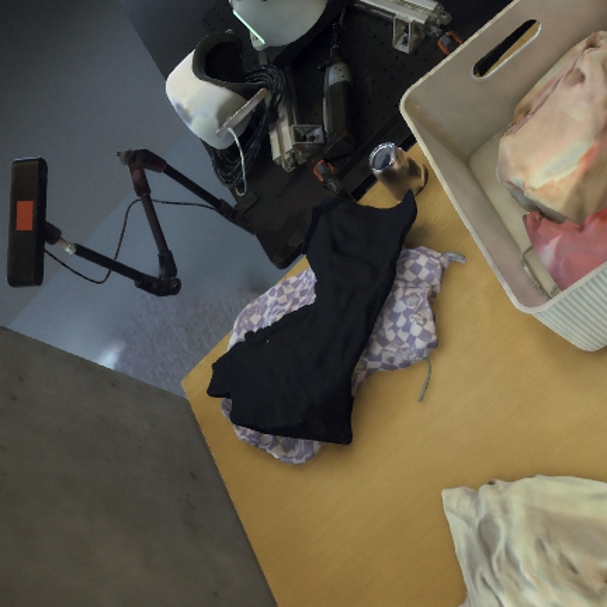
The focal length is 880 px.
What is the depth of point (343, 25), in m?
1.473
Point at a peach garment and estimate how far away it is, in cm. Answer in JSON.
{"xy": [595, 114], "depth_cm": 100.8}
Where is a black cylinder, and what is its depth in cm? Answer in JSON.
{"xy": [337, 77], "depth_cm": 137.5}
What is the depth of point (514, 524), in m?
0.941
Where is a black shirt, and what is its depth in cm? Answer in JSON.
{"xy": [360, 250], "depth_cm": 117.1}
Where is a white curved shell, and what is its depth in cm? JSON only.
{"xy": [212, 80], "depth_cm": 138.1}
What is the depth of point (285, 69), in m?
1.496
